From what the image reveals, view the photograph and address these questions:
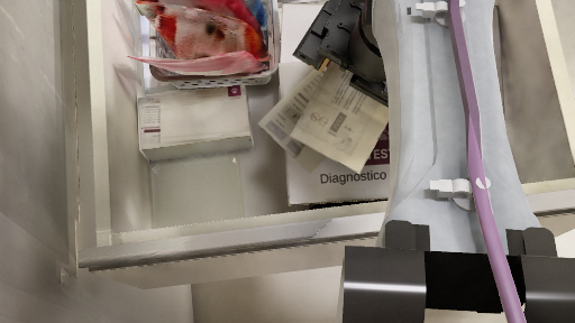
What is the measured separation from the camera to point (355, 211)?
0.644 metres

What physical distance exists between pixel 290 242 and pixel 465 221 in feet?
1.217

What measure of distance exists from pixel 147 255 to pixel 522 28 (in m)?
0.475

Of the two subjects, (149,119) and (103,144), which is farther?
(149,119)

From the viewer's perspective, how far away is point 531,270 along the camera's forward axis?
23.8 centimetres

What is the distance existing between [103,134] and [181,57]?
22.0cm

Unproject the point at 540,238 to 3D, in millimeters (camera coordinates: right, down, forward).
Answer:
(94, 29, 247)

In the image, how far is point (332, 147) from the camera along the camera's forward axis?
63.8 cm

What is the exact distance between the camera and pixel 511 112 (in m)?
0.814

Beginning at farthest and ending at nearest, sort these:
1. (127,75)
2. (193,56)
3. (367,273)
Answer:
(193,56) → (127,75) → (367,273)

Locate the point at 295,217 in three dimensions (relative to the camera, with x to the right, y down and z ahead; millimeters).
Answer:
(8, 54, 645)

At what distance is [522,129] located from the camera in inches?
30.78

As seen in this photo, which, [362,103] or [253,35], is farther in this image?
[253,35]

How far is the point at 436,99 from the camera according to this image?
28.9 cm

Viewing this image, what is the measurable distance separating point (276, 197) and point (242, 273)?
10.8cm

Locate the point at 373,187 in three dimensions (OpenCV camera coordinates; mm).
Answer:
(89, 27, 691)

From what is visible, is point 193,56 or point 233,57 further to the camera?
point 193,56

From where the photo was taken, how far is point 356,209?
64.5 cm

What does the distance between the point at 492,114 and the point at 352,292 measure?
0.347ft

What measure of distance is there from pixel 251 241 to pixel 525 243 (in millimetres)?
389

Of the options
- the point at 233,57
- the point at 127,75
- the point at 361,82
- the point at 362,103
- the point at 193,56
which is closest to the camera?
the point at 361,82

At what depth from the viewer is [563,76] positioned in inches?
26.52

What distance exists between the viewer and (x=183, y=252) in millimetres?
613
